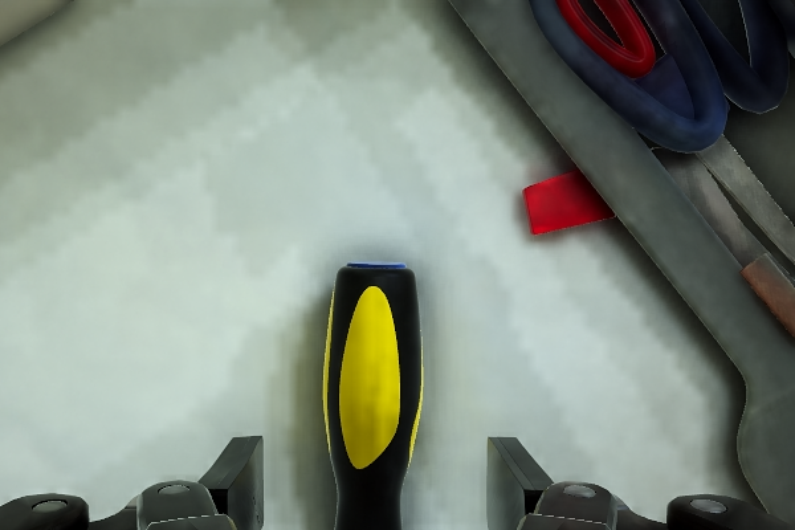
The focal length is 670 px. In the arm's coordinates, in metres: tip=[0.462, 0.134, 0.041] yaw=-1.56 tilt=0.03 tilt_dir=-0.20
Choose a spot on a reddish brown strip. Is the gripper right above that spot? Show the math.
Reddish brown strip: pixel (765, 281)
Going straight down, the gripper lands at: (373, 447)
Error right in the image ≈ 0.114 m
Error up in the image ≈ 0.046 m
Image right, in the arm's axes = (cos(yaw), sin(yaw)) = (cos(-1.56), sin(-1.56)) = (0.011, -1.000)
Image up, in the arm's axes = (-sin(yaw), cos(yaw)) = (1.000, 0.011)
Move = error right · image right + error up · image up = 0.114 · (0.011, -1.000) + 0.046 · (1.000, 0.011) = (0.047, -0.113) m
New position = tip + move = (0.462, 0.134) + (0.047, -0.113) = (0.509, 0.021) m
Length of the move = √(0.047² + (-0.113)²) = 0.122 m
Lined up (within 0.02 m)? 0.122 ≥ 0.02, so no
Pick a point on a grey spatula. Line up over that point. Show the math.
Grey spatula: pixel (738, 326)
Going straight down, the gripper lands at: (373, 447)
Error right in the image ≈ 0.108 m
Error up in the image ≈ 0.032 m
Image right, in the arm's axes = (cos(yaw), sin(yaw)) = (cos(-1.56), sin(-1.56)) = (0.011, -1.000)
Image up, in the arm's axes = (-sin(yaw), cos(yaw)) = (1.000, 0.011)
Move = error right · image right + error up · image up = 0.108 · (0.011, -1.000) + 0.032 · (1.000, 0.011) = (0.033, -0.108) m
New position = tip + move = (0.462, 0.134) + (0.033, -0.108) = (0.495, 0.026) m
Length of the move = √(0.033² + (-0.108)²) = 0.113 m
Already lined up (within 0.02 m)? 0.113 ≥ 0.02, so no
